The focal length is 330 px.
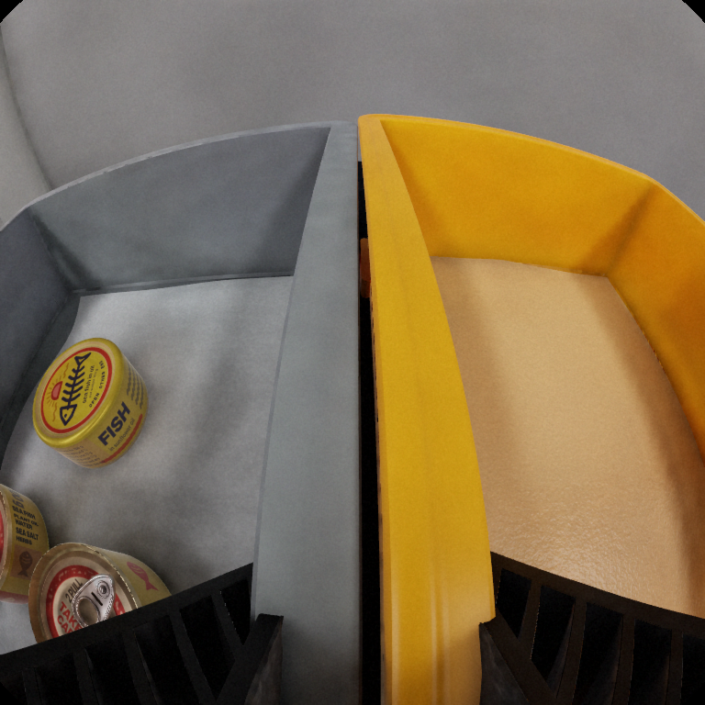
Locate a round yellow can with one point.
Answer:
[106,407]

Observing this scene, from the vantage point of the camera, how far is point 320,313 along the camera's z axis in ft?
0.22

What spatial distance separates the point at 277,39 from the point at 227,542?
57.4 centimetres

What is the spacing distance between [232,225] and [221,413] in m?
0.13

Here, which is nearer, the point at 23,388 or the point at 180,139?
the point at 23,388

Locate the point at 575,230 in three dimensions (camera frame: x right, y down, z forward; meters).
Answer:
(0.191, -0.104, 0.228)

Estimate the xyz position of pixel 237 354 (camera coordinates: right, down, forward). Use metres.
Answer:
(-0.071, 0.001, 0.198)

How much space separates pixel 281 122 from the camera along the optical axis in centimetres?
43.4

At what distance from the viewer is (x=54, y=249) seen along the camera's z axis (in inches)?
8.14

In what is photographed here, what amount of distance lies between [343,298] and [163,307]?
0.21 metres

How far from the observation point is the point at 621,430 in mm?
160

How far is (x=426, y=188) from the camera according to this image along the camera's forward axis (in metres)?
0.21

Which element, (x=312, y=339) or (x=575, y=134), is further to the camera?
(x=575, y=134)

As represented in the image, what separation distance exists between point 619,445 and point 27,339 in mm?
456

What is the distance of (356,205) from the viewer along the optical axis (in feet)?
0.31

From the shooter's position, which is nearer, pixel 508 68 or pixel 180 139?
pixel 508 68

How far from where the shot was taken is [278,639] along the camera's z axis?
3.0cm

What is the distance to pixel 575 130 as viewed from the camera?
15.40 inches
